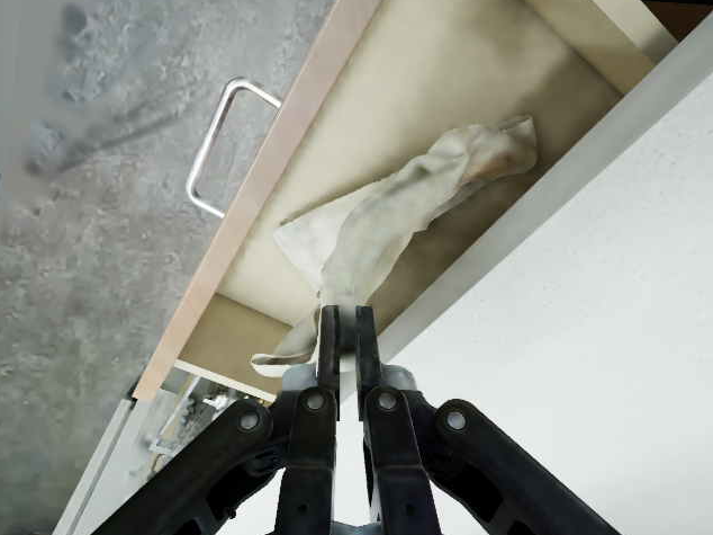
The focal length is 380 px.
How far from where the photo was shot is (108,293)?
133.1 cm

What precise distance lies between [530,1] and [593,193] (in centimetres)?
16.5

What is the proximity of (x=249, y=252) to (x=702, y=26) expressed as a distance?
35.0 centimetres

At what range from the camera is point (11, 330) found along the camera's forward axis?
1435 mm

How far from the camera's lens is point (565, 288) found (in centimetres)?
21.7

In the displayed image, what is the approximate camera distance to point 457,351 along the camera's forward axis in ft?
0.812

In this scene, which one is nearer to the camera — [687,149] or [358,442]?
[687,149]

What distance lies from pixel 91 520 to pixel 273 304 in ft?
4.578

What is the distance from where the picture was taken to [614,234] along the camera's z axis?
0.645ft

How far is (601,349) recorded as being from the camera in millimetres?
249

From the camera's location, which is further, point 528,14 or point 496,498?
point 528,14

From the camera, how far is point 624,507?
393 millimetres

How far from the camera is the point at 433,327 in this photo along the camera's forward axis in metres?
0.234

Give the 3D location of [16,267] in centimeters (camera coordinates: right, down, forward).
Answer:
(-118.2, 0.0, 125.2)

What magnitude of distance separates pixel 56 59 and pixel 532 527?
124.4 centimetres

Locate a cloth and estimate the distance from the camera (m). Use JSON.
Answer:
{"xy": [369, 247], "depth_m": 0.169}

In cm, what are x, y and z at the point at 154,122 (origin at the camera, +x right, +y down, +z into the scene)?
(-53.7, -38.4, 98.3)

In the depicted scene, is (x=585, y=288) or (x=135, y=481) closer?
(x=585, y=288)
